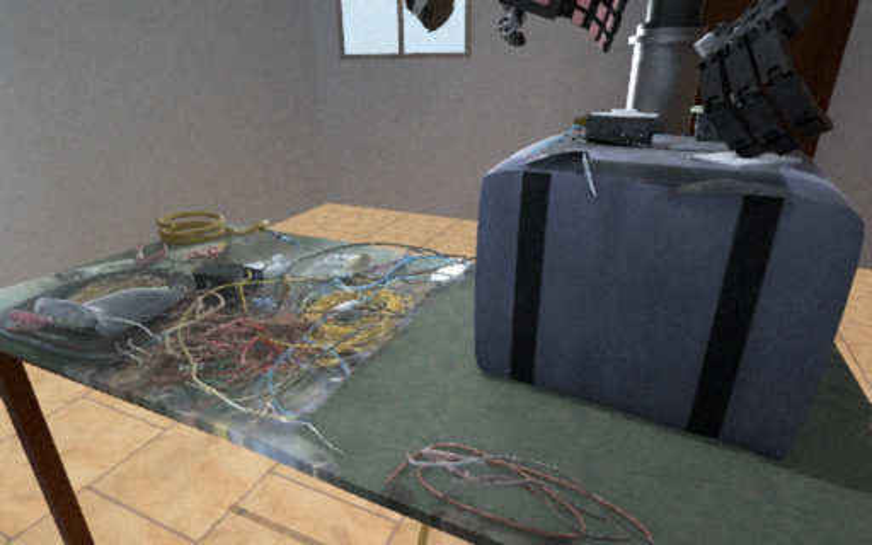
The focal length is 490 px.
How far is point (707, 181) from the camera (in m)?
0.563
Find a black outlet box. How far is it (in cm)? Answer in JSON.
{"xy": [613, 128], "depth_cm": 77.3}
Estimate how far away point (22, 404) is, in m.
1.111
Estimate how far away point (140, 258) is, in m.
1.307
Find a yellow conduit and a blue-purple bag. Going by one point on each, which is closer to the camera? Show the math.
Yellow conduit: at (169, 237), depth ~ 143.2 cm
Blue-purple bag: at (663, 286), depth ~ 63.1 cm
Depths: 63.1 < 143.2
Closer: blue-purple bag
